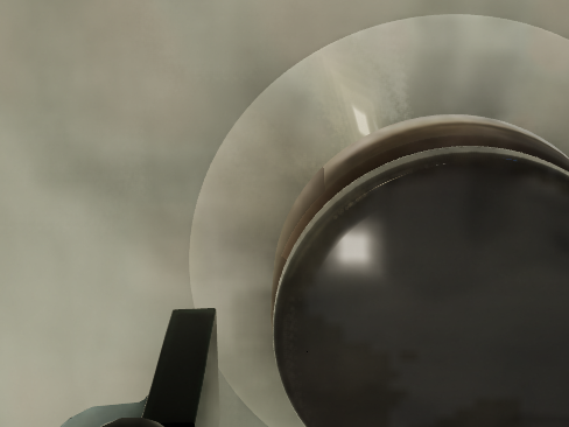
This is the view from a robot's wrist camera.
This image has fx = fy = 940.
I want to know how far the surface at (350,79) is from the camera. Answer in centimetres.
17.8 centimetres
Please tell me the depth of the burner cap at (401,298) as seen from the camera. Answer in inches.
6.4 inches
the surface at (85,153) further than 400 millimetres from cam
no
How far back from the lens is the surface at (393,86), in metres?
0.178 metres
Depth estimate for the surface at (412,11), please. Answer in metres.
0.176 metres
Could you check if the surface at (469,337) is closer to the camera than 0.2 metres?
yes
